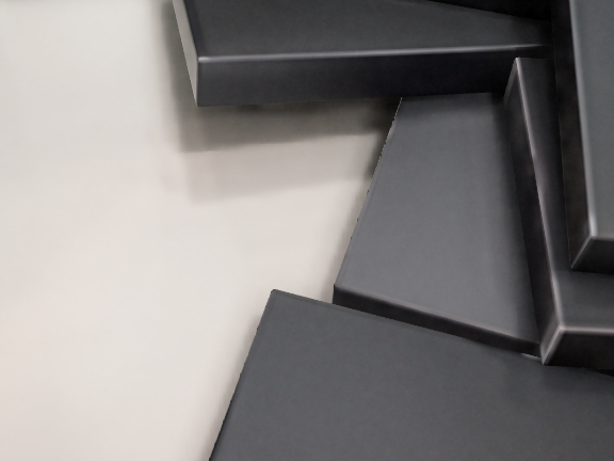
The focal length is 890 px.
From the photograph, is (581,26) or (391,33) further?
(391,33)

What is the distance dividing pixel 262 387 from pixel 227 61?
0.305 feet

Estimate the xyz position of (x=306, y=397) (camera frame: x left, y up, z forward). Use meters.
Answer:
(0.000, -0.039, 0.211)

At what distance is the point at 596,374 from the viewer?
0.22 m

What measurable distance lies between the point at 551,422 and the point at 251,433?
70 millimetres

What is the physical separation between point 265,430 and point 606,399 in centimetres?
8.2

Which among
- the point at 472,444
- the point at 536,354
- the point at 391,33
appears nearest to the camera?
the point at 472,444

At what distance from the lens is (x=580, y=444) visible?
0.678ft

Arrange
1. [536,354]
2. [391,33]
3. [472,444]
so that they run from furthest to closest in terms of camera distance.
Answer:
[391,33], [536,354], [472,444]

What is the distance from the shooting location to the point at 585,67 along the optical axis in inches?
8.99

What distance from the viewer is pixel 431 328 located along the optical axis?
23.3 cm

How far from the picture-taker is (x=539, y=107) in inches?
9.91

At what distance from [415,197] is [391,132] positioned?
0.03 meters

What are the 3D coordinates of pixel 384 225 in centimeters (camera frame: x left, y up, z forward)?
(-2.1, 0.1, 24.5)

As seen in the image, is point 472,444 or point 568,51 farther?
point 568,51

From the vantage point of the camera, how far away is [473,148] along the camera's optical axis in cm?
26.4

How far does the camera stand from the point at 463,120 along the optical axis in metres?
0.27

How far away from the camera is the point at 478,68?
27.1cm

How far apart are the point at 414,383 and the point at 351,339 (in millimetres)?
19

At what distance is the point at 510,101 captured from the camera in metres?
0.27

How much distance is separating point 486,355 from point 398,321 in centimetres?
2.3

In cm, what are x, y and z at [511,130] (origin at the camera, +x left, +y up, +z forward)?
(-6.0, 2.9, 26.4)

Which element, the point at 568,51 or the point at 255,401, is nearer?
the point at 255,401
